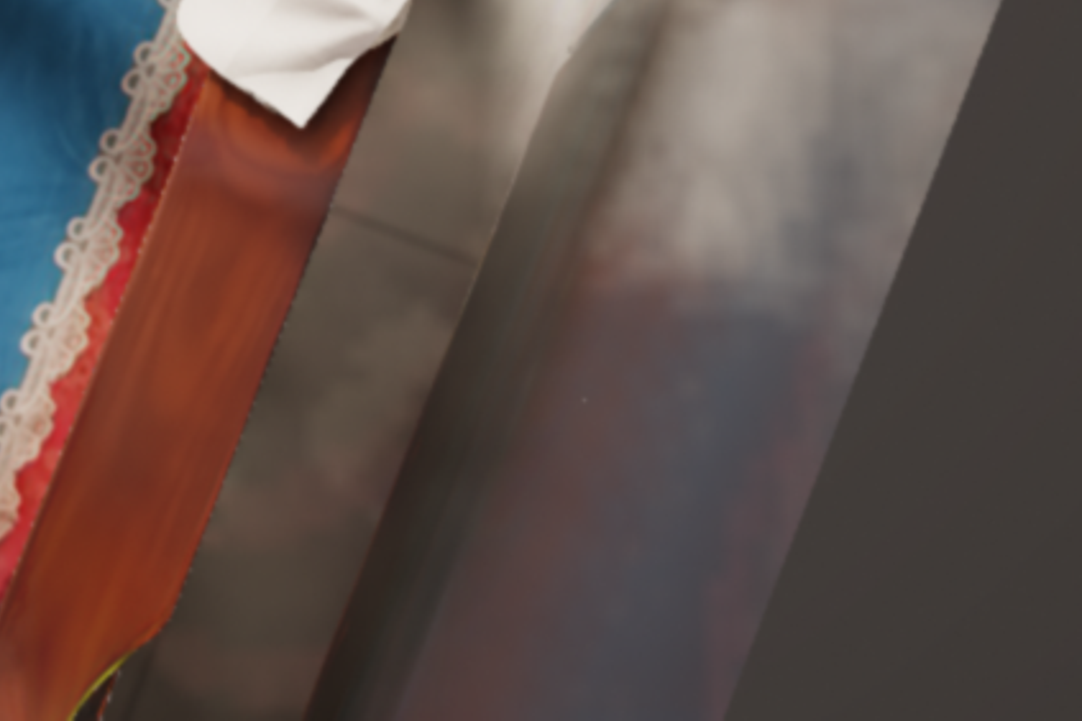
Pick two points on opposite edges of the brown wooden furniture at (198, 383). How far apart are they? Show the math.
Real size ≈ 7.7 cm
Edge pixels: (102, 346), (252, 405)
Size in pixels = sqrt((252 - 102)^2 + (405 - 346)^2) = 161 px
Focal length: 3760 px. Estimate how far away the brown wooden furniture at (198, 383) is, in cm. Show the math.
Distance = focal length * real size / size in pixels = 3760 * 7.7 / 161 = 179.8 cm
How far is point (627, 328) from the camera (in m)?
1.16
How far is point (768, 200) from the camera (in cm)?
90.9
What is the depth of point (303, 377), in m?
2.44
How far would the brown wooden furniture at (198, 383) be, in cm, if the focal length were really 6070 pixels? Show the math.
Distance = focal length * real size / size in pixels = 6070 * 7.7 / 161 = 290.3 cm
